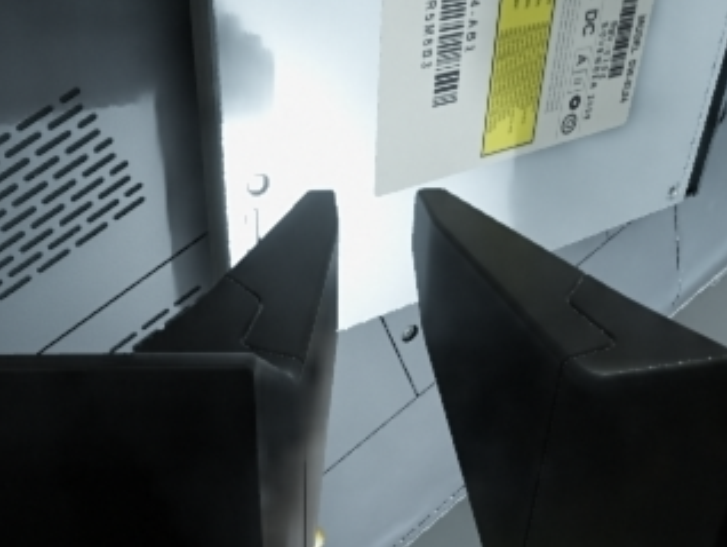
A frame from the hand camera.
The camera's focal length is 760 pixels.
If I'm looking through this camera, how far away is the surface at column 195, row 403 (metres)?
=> 0.039 metres
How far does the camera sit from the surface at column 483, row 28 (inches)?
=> 5.4 inches
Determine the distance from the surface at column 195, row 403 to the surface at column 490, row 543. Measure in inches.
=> 2.3 inches
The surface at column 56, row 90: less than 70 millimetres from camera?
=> Nope
